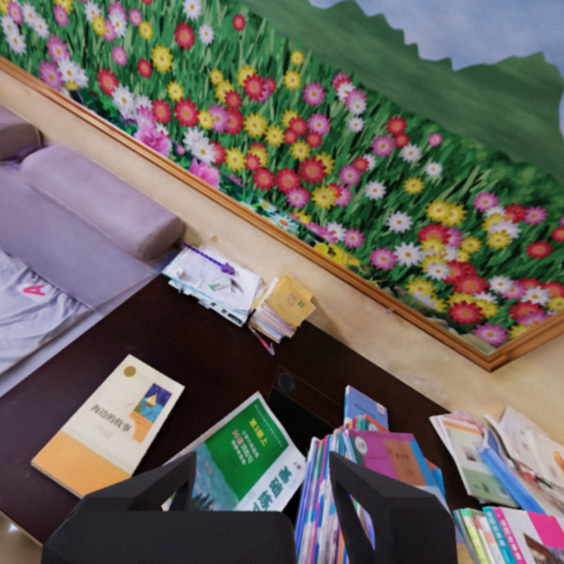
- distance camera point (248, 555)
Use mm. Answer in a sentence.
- The camera is 85 mm from point (248, 555).
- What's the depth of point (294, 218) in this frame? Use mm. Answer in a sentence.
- Point (294, 218) sits about 891 mm away.
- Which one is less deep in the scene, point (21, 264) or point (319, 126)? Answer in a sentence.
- Point (319, 126) sits closer.
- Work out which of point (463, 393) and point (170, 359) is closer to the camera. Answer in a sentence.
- Pretty sure it's point (170, 359).
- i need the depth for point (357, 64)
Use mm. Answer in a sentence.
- That's 597 mm.
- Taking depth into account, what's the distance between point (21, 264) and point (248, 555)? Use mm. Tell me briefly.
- Roughly 1434 mm in a straight line.
